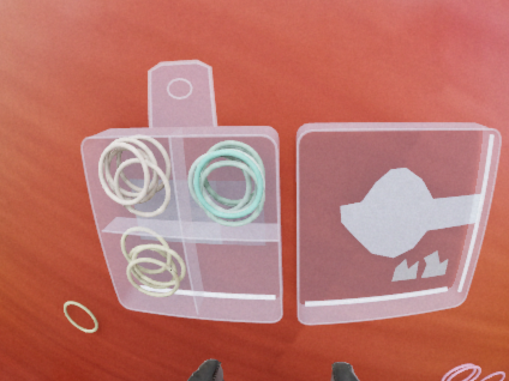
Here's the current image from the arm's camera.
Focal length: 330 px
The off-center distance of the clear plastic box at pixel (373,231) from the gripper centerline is 0.032 m right.
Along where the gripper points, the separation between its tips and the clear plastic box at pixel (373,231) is 0.036 m.
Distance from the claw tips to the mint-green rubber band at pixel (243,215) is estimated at 0.049 m.
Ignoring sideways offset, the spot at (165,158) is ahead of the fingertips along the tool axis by 0.035 m.
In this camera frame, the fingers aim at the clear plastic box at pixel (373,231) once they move up.
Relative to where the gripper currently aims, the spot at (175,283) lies 0.038 m left and 0.009 m up.
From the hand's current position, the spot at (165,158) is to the left.
